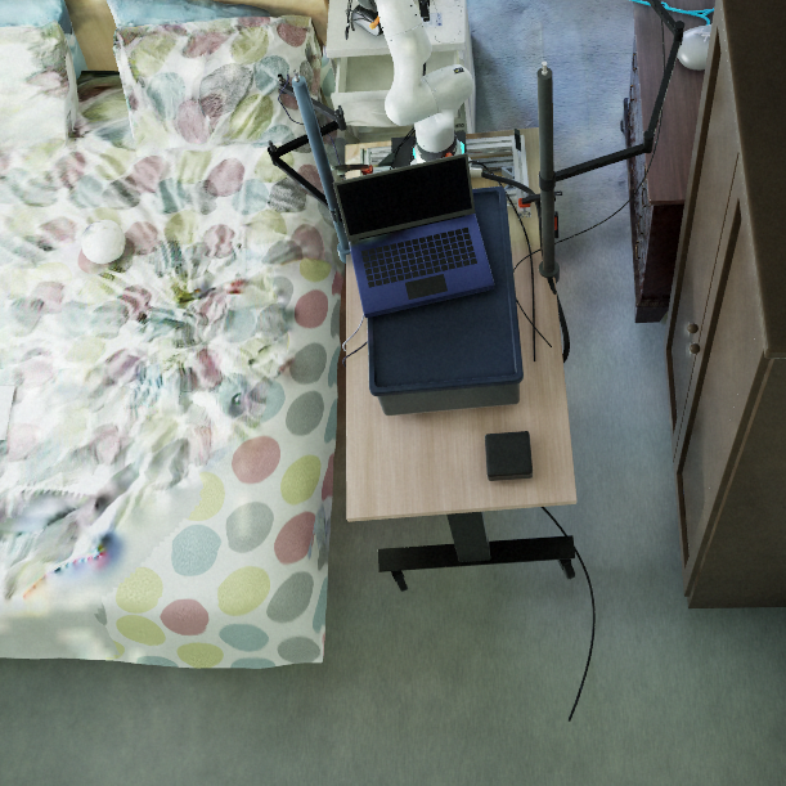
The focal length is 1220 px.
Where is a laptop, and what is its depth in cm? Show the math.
Pixel: (432, 234)
Endpoints: (400, 167), (430, 303)
Size in pixels = sqrt((430 - 400)**2 + (303 - 167)**2) = 139 px
Real size ~ 36.8 cm
Distance = focal length * real size / size in pixels = 1220 * 36.8 / 139 = 323.0 cm
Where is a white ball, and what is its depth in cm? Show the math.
Pixel: (98, 234)
Endpoints: (103, 219), (103, 263)
Size in pixels = 263 - 219 = 44 px
Real size ~ 14.2 cm
Distance = focal length * real size / size in pixels = 1220 * 14.2 / 44 = 393.7 cm
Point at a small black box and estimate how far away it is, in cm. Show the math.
Pixel: (501, 449)
Endpoints: (506, 432), (510, 479)
Size in pixels = sqrt((510 - 506)**2 + (479 - 432)**2) = 47 px
Real size ~ 12.5 cm
Distance = focal length * real size / size in pixels = 1220 * 12.5 / 47 = 324.5 cm
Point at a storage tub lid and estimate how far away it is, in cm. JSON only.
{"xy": [486, 358], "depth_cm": 316.6}
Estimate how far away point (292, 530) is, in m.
3.562
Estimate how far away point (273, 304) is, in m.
3.881
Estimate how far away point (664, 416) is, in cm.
403.7
